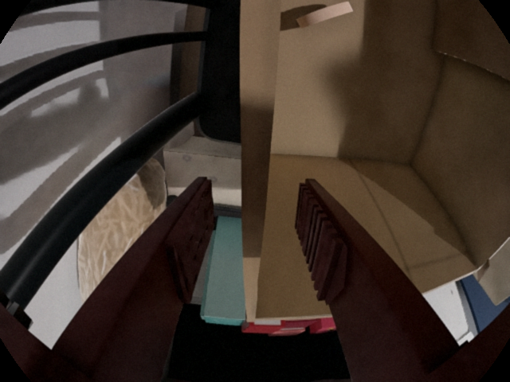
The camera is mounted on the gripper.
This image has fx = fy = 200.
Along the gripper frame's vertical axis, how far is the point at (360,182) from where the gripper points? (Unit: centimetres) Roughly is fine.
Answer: Down 5 cm
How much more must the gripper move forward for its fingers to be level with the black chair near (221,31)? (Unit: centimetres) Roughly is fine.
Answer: ~17 cm
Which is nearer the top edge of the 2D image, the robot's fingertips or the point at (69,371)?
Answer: The robot's fingertips
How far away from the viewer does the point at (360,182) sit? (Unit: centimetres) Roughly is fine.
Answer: ~26 cm
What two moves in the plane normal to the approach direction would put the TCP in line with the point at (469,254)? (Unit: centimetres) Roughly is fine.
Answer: Right 29 cm / down 10 cm
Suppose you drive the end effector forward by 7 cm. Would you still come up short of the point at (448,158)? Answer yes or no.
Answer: Yes
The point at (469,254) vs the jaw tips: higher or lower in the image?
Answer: Lower
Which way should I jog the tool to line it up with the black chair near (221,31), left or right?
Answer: Left
